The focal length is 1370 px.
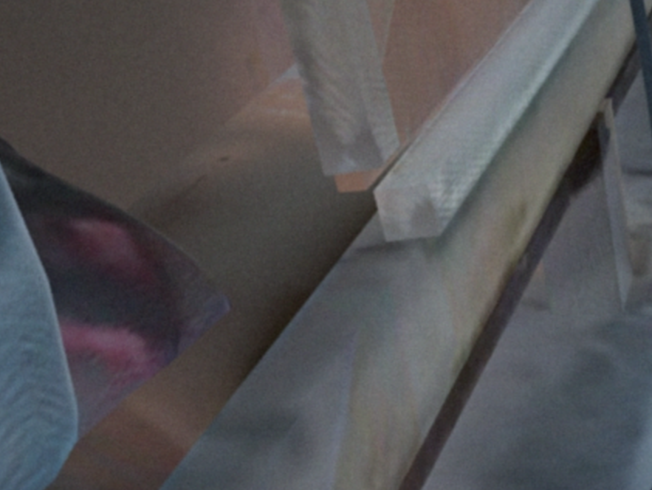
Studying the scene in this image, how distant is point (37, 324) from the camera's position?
1.325 feet

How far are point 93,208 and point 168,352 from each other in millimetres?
69

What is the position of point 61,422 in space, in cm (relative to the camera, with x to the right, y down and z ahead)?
(-7.9, 5.3, 41.7)

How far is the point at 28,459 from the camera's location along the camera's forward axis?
1.320 ft

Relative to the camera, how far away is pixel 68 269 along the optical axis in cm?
53.0

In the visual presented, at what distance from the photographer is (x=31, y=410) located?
400 mm

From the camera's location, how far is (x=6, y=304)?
391mm

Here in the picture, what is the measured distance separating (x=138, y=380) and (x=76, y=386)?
3.8cm

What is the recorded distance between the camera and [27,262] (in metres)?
0.404

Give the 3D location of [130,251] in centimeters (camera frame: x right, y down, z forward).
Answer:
(-7.8, 0.3, 55.6)

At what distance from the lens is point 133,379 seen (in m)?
0.530

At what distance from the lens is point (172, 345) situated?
1.826 ft

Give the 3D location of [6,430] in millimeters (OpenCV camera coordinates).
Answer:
(-89, 52, 393)

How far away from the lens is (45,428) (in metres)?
0.408
